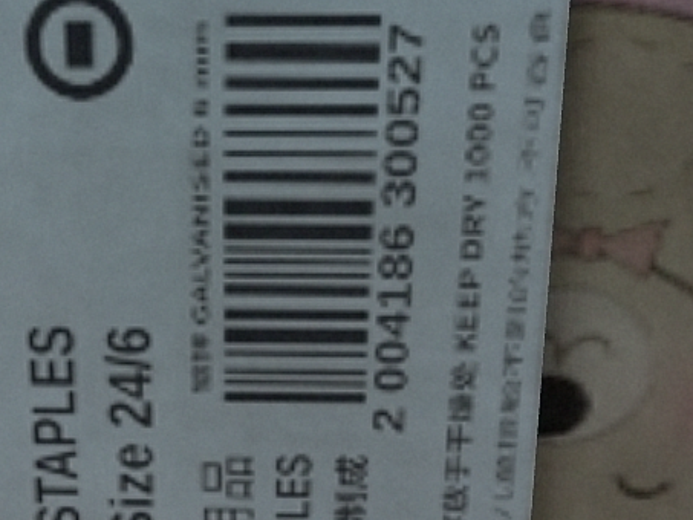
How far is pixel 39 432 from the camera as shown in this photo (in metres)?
0.101

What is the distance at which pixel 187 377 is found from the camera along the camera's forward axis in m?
0.100

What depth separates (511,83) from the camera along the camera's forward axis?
9.3 cm

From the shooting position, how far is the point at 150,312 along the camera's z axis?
0.098 metres

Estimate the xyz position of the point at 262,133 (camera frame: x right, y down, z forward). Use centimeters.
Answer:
(-0.5, -0.8, 9.3)

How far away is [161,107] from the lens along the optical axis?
0.302ft

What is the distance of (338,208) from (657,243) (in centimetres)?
3.2

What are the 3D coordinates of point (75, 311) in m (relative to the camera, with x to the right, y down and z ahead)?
(-0.017, 0.003, 0.097)

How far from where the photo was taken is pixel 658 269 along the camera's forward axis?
4.67 inches

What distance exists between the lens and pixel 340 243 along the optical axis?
0.317ft

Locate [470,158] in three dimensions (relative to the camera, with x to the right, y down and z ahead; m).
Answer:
(0.007, -0.006, 0.095)

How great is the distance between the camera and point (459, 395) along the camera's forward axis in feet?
0.333

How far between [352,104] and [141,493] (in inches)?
1.19

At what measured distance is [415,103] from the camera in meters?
0.093
